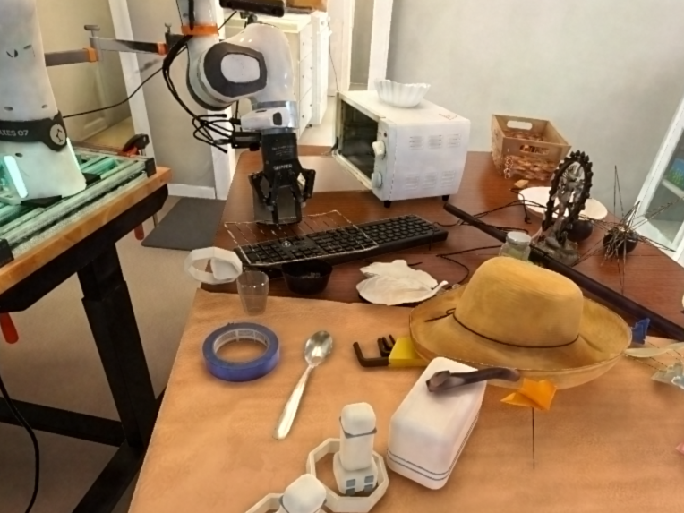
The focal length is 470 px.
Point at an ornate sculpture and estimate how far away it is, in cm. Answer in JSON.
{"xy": [561, 247], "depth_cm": 99.4}
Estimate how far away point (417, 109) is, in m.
1.20
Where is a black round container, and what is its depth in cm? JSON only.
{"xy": [290, 270], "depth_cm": 87.0}
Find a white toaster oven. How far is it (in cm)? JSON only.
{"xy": [431, 142], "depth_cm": 112.3}
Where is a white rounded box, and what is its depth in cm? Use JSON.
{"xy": [444, 431], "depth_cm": 48.8}
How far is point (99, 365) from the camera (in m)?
1.76
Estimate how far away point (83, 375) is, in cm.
171.3
